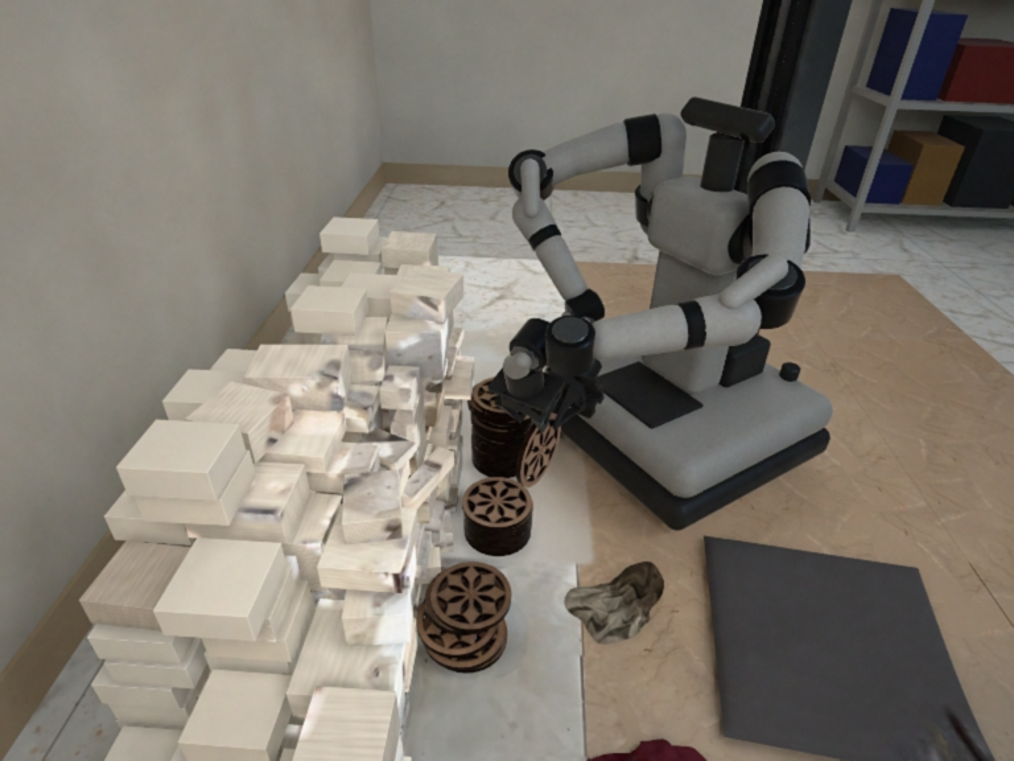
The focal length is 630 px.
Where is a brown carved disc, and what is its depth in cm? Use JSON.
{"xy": [494, 518], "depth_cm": 119.4}
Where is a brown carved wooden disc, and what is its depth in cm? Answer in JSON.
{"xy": [534, 437], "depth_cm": 104.4}
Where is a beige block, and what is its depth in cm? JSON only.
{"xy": [201, 456], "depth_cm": 69.7}
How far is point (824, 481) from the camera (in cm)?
143.2
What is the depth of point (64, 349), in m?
0.998
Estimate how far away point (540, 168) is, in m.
1.213
